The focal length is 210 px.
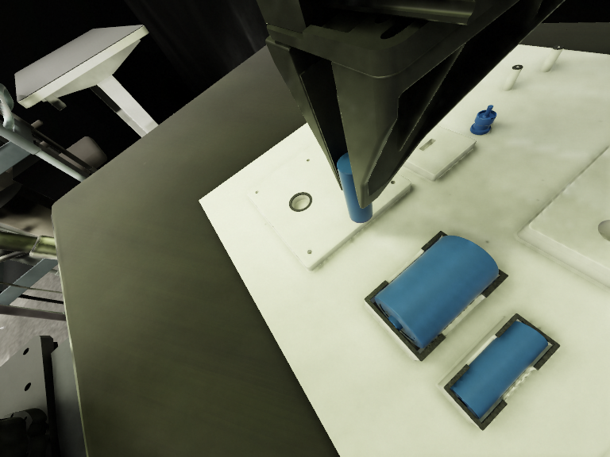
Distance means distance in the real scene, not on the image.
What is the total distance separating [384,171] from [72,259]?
375 millimetres

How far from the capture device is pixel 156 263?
0.223 metres

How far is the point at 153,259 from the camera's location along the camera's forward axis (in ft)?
0.743

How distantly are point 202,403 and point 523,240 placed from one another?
239 mm

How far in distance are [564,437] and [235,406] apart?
0.169m

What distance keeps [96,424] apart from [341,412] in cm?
18.5

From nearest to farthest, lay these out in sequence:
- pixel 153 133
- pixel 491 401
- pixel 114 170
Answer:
pixel 491 401
pixel 114 170
pixel 153 133

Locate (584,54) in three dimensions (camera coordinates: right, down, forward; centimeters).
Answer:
(26.7, -16.6, 20.1)

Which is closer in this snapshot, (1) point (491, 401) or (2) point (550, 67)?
(1) point (491, 401)

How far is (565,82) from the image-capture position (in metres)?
0.190

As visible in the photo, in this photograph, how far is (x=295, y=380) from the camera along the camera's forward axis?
0.137 meters

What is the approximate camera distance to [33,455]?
146 millimetres

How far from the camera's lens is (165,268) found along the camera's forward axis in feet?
0.707

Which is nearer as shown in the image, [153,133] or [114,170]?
[114,170]

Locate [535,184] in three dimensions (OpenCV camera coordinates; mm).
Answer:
(166, -32, 152)

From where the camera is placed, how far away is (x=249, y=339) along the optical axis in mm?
158

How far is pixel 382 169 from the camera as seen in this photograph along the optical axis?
10.0 cm
